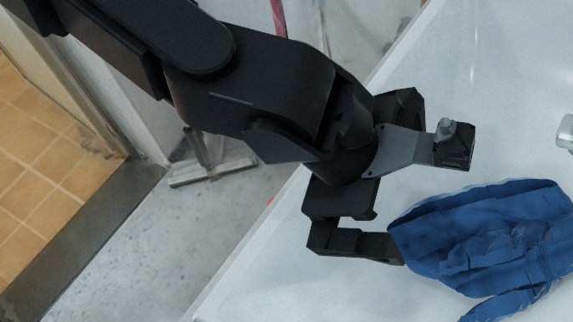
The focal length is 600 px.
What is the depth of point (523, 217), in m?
0.60
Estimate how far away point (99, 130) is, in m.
1.82
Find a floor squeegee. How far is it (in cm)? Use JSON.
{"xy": [216, 171], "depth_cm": 175.7}
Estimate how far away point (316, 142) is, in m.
0.42
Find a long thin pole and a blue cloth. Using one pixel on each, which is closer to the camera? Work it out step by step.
Long thin pole: pixel (315, 5), depth ≈ 114.7 cm
Blue cloth: pixel (519, 242), depth ≈ 56.8 cm
Depths: 56.8 < 114.7
Closer: blue cloth
